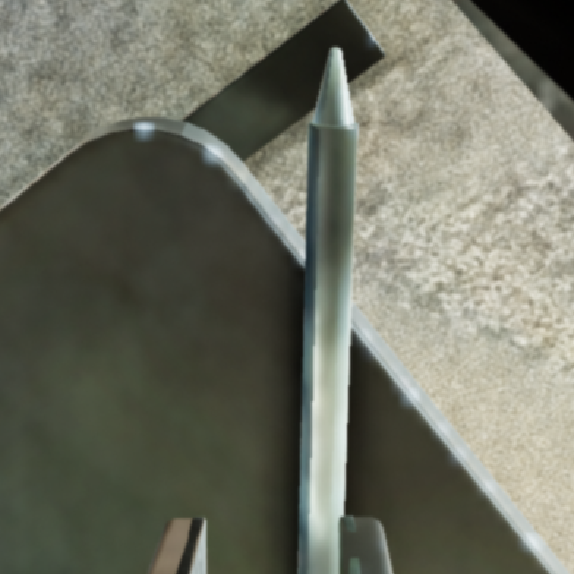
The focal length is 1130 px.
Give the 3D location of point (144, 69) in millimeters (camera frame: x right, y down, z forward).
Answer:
(-132, -201, 1047)

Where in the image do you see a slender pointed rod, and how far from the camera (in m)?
(328, 470), 0.243 m

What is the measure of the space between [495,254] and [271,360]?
0.879 m

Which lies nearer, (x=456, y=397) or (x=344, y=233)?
(x=344, y=233)

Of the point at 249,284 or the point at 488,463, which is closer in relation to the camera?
the point at 249,284

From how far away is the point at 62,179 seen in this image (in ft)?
0.768

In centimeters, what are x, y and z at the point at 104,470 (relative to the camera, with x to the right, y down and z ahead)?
(-4.1, 4.2, 25.5)

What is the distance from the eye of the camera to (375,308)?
1.118 m

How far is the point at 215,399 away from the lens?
24.9 cm

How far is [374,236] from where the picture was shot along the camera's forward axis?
3.592 feet

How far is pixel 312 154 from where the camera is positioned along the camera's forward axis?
0.733 ft

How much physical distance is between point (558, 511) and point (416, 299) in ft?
0.942

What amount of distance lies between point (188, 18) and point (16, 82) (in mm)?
171

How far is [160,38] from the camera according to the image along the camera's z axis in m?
1.038

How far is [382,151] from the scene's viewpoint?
3.506 feet

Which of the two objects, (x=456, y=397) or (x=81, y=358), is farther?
(x=456, y=397)

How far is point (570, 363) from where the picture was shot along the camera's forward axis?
1135 mm

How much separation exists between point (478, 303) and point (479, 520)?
0.870 metres
